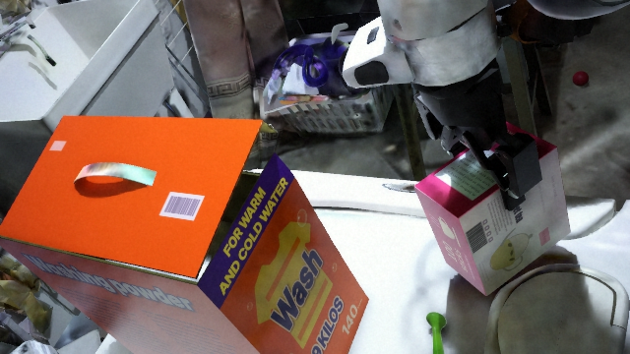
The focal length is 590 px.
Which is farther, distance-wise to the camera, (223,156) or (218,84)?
(218,84)

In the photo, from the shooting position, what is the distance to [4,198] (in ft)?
6.551

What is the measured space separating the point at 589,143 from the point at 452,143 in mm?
1540

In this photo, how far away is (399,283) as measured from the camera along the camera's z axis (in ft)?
2.394

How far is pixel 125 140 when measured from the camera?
0.606 meters

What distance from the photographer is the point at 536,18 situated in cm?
47.1

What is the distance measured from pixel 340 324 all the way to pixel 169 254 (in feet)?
0.825

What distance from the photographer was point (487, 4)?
44.2 centimetres

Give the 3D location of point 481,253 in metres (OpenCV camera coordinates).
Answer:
(0.170, 0.078, 0.601)

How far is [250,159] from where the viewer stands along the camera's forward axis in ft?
8.072

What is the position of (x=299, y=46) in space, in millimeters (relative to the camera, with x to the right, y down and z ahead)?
(-57, -489, 2210)

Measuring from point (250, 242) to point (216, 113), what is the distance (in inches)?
76.86

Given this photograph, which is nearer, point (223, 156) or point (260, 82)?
point (223, 156)

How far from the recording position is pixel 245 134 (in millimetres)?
531

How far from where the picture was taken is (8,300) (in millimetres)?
1960

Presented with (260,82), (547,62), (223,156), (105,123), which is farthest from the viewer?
(260,82)

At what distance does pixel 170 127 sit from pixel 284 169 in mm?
123
